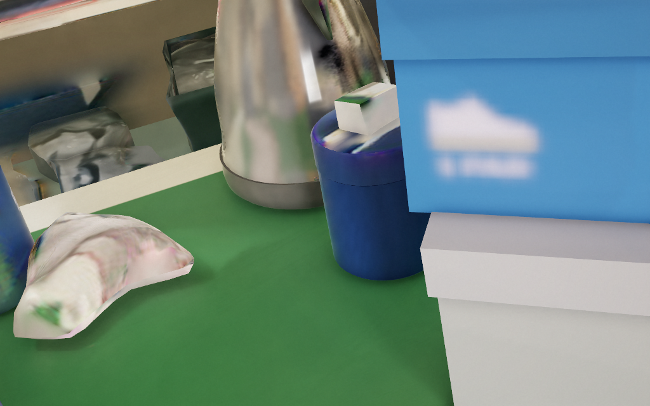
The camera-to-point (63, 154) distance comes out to 1685 mm.
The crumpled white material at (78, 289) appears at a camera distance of 488 mm.
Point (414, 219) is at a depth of 474 mm.
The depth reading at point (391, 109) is 467 mm.
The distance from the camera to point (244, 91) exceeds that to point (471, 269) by 226 mm.
